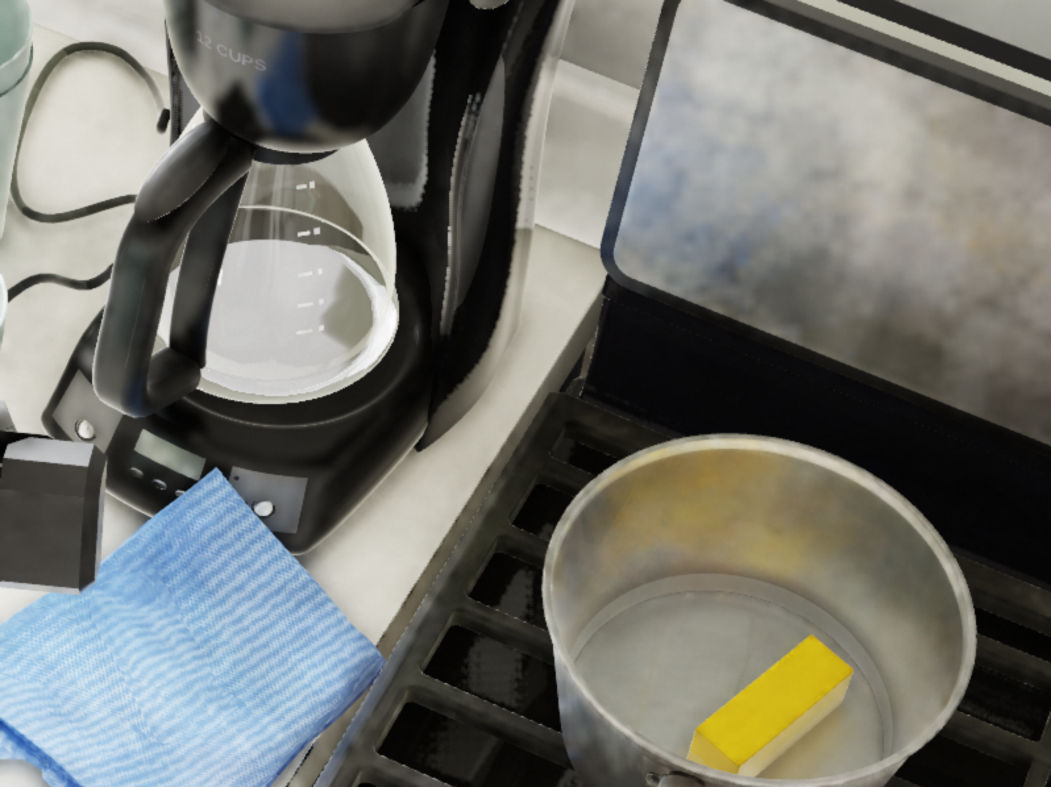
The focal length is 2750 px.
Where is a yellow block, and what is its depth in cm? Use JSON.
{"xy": [798, 703], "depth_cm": 125.0}
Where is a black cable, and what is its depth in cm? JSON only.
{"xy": [94, 46], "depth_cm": 155.8}
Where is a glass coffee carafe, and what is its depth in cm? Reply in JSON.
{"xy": [271, 312], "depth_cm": 131.0}
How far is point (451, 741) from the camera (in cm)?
129.1
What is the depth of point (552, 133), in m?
1.508
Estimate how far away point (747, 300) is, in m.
1.333
